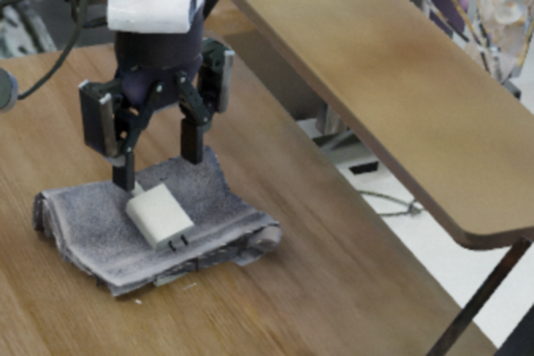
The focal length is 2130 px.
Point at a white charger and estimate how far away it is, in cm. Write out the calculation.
Pixel: (160, 214)
Endpoints: (139, 229), (177, 201)
Apparent size = sqrt((177 - 139)^2 + (229 - 201)^2) = 47 px
True size ≈ 4.0 cm
Depth = focal length * true size / apparent size = 2130 * 4.0 / 47 = 181.3 cm
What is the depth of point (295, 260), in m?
1.826
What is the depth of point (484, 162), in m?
1.721
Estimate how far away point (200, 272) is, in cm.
180.4
